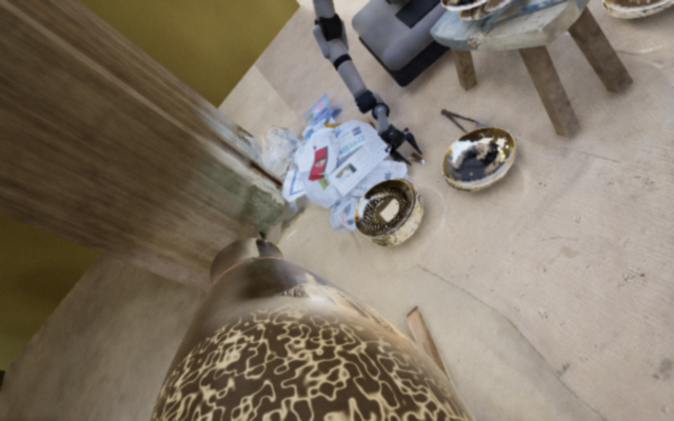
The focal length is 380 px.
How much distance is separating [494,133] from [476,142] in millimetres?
56

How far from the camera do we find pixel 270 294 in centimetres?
78.0

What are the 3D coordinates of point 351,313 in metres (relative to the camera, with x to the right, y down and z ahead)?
(0.027, 0.192, 0.715)

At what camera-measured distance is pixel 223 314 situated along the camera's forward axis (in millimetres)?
758

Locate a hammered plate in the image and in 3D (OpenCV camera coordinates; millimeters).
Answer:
(383, 204), at (148, -18, 1203)

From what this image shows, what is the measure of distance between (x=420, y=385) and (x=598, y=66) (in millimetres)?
885

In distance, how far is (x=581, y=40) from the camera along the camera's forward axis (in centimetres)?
90.8

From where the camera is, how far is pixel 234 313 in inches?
29.10

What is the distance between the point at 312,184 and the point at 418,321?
2.391 ft

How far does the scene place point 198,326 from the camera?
787mm

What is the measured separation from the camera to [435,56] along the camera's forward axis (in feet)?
4.532

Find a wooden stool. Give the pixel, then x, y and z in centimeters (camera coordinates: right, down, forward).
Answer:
(610,73), at (67.2, -33.8, 93.8)

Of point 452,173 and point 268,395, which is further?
point 452,173

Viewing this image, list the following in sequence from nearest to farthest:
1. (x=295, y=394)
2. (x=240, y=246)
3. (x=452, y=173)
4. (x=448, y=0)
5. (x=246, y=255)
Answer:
(x=295, y=394) < (x=448, y=0) < (x=452, y=173) < (x=246, y=255) < (x=240, y=246)

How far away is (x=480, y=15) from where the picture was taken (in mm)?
989

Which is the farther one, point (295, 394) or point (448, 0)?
point (448, 0)

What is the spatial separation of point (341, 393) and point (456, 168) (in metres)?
0.795

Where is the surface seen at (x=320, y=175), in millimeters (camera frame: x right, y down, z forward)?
(-66, -142, 1532)

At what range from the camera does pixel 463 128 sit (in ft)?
4.040
